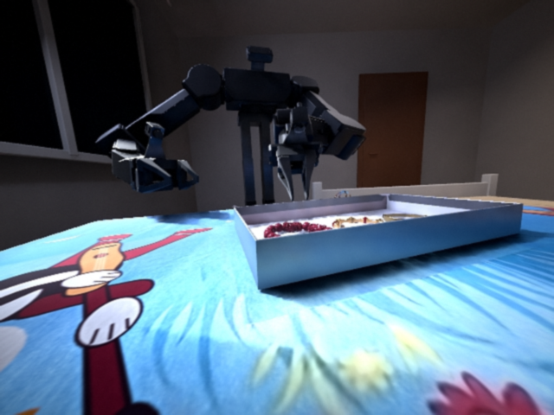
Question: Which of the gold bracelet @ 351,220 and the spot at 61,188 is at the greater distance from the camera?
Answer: the spot at 61,188

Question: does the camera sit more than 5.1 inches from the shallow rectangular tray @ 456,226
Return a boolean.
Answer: true

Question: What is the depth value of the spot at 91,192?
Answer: 47.0 inches

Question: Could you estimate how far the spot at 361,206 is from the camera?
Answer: 14.2 inches

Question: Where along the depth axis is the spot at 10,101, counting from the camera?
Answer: 32.8 inches

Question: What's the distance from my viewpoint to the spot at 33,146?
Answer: 34.8 inches

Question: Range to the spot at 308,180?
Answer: 13.4 inches

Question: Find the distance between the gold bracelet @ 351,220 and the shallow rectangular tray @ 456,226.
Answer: 4.5 inches

